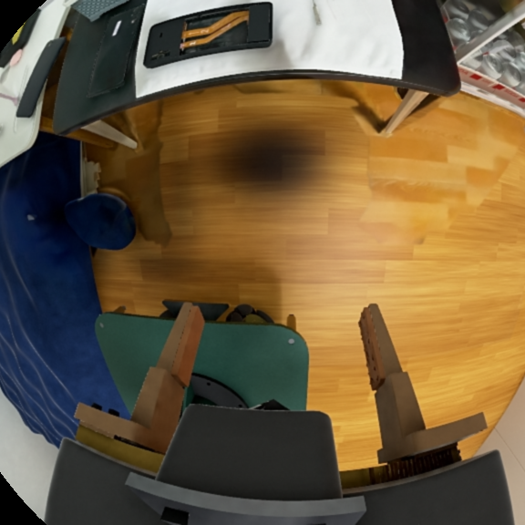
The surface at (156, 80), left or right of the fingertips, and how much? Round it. About 18 cm to the left.
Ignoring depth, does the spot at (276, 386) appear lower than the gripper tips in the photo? Yes.
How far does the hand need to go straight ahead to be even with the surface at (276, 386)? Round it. The surface at (276, 386) is 13 cm ahead.
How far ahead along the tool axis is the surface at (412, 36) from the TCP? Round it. Approx. 31 cm.
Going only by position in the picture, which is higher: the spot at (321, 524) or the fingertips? The fingertips are higher in the picture.
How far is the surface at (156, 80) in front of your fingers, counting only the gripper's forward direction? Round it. 28 cm ahead.
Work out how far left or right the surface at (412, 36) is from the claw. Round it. About 18 cm to the right, I think.
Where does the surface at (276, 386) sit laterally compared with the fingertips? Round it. Best guess: 3 cm to the left.
